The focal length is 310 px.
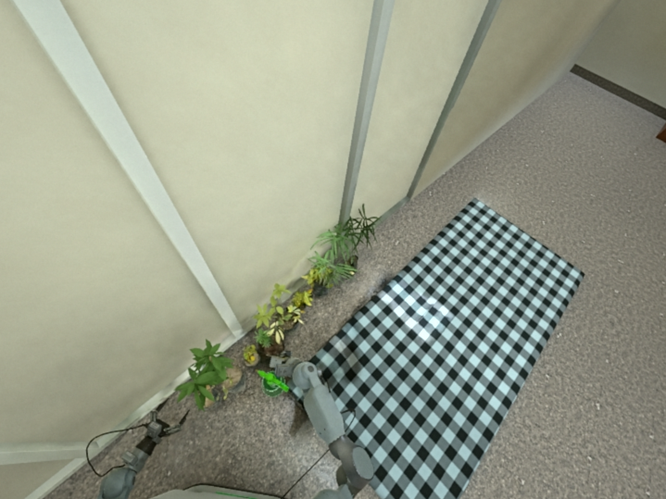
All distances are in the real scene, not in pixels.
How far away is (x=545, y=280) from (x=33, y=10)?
245.0 cm

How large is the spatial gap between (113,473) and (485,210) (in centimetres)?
247.7

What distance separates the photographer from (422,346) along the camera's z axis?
1733 mm

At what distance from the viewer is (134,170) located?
649 mm

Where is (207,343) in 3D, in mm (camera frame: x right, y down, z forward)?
(-500, 376, 1260)

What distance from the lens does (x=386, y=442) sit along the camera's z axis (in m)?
1.48

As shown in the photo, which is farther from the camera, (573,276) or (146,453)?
(573,276)

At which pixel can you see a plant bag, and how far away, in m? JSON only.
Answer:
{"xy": [239, 380], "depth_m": 1.509}

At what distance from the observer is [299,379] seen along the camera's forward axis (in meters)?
1.17

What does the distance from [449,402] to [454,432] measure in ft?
0.44

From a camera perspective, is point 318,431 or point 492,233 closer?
point 318,431

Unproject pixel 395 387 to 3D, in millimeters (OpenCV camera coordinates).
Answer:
(326, 713, 1613)

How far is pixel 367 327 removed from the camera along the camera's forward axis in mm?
1766

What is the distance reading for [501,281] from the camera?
1988mm

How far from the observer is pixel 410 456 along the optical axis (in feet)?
4.79

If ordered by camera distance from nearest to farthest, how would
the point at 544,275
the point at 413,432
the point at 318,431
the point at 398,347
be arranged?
1. the point at 318,431
2. the point at 413,432
3. the point at 398,347
4. the point at 544,275

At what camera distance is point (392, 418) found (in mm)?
1535

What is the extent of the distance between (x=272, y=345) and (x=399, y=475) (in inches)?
32.87
